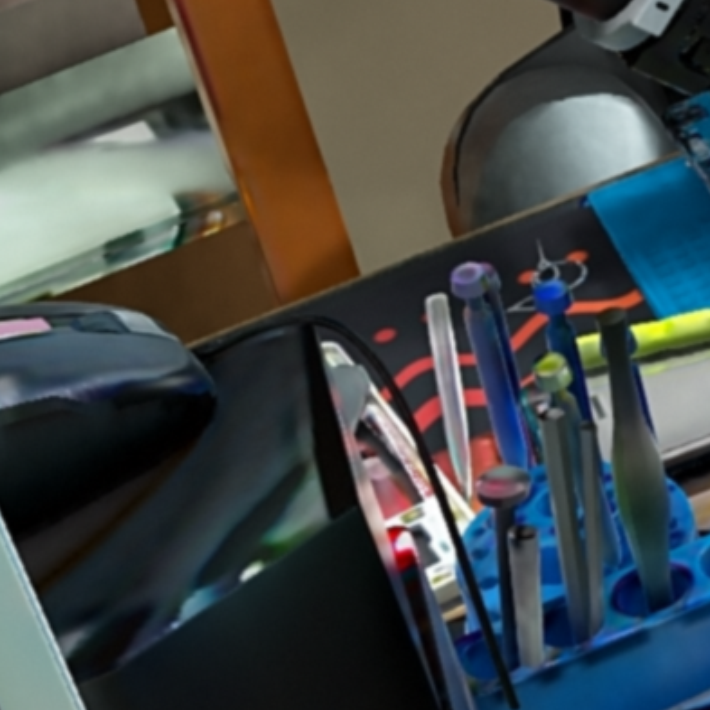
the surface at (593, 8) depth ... 1108 millimeters.
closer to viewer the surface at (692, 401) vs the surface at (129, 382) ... The surface at (129, 382).
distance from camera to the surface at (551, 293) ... 942 millimeters.
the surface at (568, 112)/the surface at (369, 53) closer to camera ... The surface at (568, 112).
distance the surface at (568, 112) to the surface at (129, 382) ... 579 millimeters.
